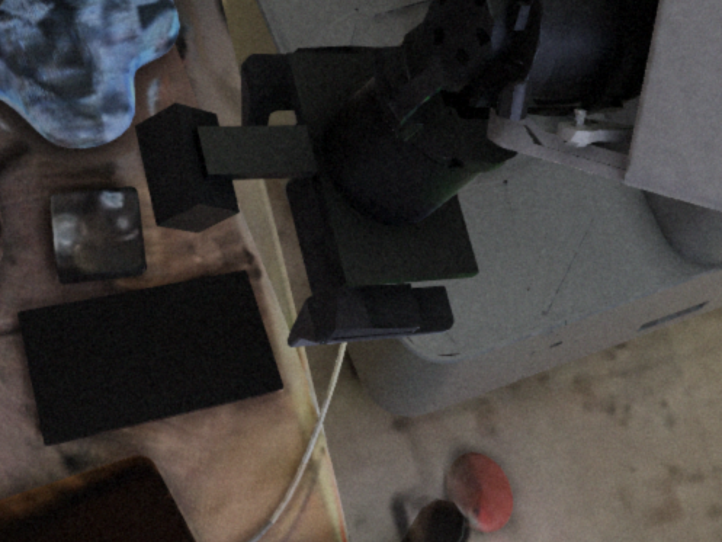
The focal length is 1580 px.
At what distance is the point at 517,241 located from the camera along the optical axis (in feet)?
4.741

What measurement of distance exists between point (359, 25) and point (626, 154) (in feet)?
3.239

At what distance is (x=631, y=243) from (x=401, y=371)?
0.243 m

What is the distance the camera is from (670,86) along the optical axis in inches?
20.22

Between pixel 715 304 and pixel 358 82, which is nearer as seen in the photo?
pixel 358 82

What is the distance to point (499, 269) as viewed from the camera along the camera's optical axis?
1.433 m

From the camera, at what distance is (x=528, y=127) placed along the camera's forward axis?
21.89 inches

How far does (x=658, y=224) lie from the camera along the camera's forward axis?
4.822 feet

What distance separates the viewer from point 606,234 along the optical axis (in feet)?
4.795

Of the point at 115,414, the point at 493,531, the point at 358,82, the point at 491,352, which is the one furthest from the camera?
the point at 493,531

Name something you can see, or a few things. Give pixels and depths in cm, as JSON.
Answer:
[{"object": "small black box", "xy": [95, 241], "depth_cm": 82.7}, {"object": "black rectangular slab", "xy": [144, 333], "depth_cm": 82.1}]

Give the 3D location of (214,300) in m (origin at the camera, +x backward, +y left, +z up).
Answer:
(-0.832, 0.077, -0.015)

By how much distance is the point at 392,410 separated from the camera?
155.8 centimetres

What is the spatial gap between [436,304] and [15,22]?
30.6 cm

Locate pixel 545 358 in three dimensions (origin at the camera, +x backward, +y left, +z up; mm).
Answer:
(-1541, -180, -85)

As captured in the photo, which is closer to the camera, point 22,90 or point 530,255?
point 22,90

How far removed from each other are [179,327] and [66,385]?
0.215 feet

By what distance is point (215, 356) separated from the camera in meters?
0.822
